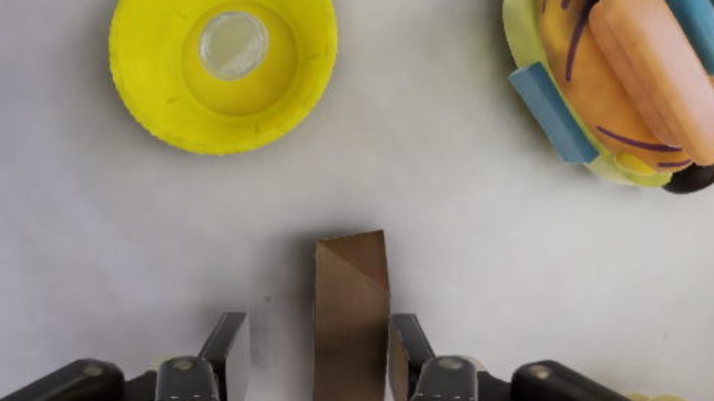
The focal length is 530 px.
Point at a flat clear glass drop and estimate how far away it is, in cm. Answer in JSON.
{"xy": [242, 50], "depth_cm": 14.0}
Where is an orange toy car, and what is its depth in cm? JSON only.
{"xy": [639, 103], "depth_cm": 10.9}
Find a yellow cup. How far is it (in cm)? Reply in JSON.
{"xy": [269, 112], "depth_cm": 15.6}
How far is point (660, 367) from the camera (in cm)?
16.9
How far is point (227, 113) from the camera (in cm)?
15.6
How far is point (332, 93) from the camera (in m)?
0.158
